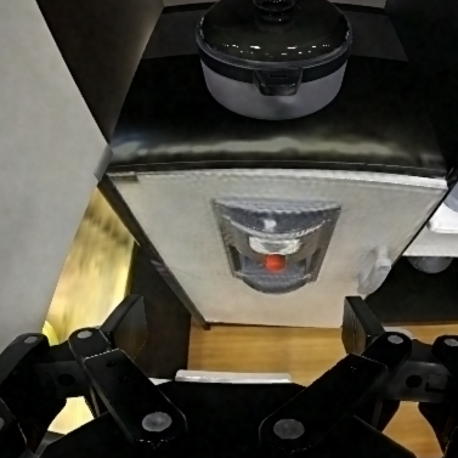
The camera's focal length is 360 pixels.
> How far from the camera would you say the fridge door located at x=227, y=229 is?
13.6 inches.
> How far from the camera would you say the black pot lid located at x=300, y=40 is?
8.2 inches.
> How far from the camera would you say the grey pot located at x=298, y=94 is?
9.5 inches.
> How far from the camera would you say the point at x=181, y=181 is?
11.0 inches.
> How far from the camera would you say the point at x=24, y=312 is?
7.3 inches.
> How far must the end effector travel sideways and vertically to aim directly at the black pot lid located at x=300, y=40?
1.3 inches to the right, 5.9 inches up.
